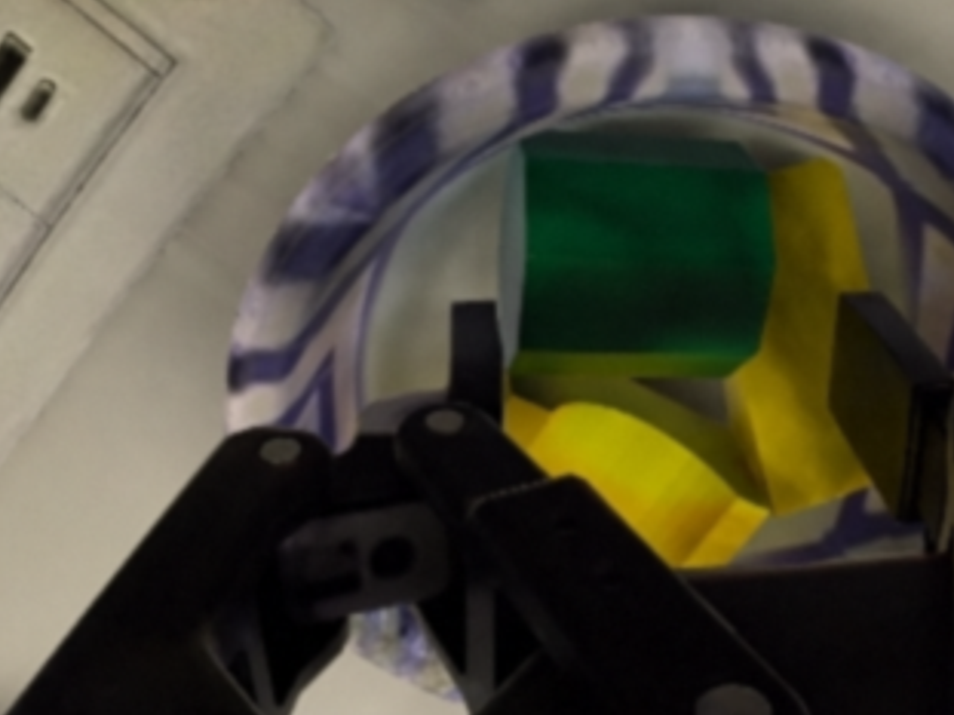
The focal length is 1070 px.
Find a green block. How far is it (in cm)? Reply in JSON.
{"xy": [651, 256], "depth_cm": 16.2}
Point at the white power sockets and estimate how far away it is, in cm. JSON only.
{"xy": [136, 53], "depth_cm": 17.9}
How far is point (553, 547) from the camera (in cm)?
9.1
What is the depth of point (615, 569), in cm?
8.8
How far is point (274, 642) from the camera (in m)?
0.12
